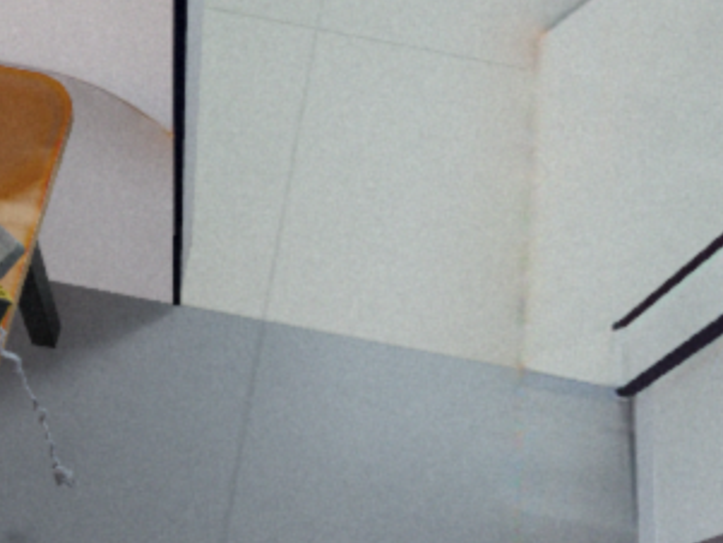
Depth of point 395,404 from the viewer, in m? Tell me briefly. Around 1.96 meters.
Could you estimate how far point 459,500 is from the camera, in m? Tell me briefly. I'd estimate 1.90 meters.
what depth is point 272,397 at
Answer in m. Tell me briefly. Roughly 1.92 meters from the viewpoint.
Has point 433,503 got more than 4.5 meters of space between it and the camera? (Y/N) N
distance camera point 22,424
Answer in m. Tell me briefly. About 1.80 meters from the camera.
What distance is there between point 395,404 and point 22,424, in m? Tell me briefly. ~0.74 meters
